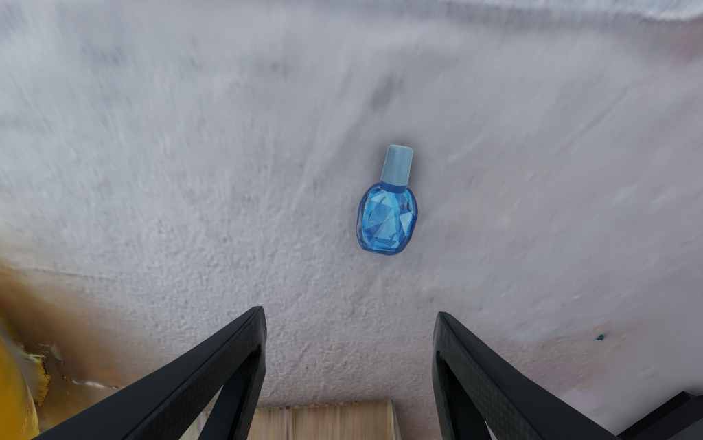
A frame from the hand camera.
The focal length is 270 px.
how do i move the hand so it points straight at the small blue bottle @ x=391, y=223, left/right and up/down
Answer in cm. right: 2.0 cm; up: 1.3 cm
how do i move the hand so it points straight at the surface at x=662, y=419, left/right and up/down
Answer in cm. right: 22.2 cm; down: 13.8 cm
how do i move the hand so it points straight at the surface at x=280, y=409, left/right and up/down
Answer in cm. left: 5.8 cm; down: 15.9 cm
how do i move the hand so it points straight at the surface at x=353, y=413, left/right and up/down
Answer in cm. right: 0.1 cm; down: 14.7 cm
How far does the arm still need to advance before the fingertips are even with the surface at x=662, y=419? Answer in cm. approx. 5.2 cm
What is the depth gap between the gripper fingertips and the small blue bottle @ x=391, y=223, along the approach direction only? Answer in cm. approx. 5.4 cm
Estimate depth: the surface at x=353, y=413. Answer in cm. approx. 20.7 cm
